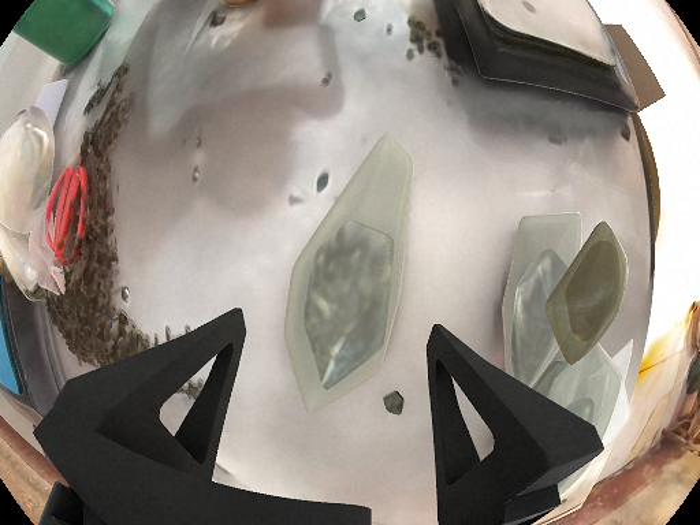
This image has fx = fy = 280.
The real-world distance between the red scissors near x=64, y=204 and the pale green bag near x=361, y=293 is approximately 26.8 centimetres.
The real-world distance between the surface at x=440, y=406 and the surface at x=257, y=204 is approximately 15.4 centimetres.
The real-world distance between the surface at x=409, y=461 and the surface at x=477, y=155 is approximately 23.3 centimetres.
